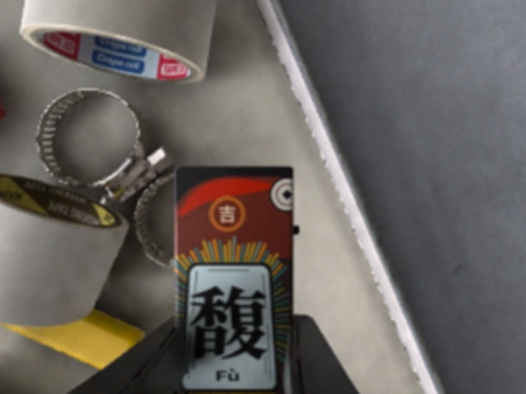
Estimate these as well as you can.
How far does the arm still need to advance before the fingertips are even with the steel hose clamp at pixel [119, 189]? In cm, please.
About 6.4 cm.
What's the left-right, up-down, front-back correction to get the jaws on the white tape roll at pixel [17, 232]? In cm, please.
About 6.0 cm to the left, 1.3 cm up and 2.5 cm forward.
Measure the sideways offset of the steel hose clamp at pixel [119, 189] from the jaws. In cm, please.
Something like 4.9 cm to the left.
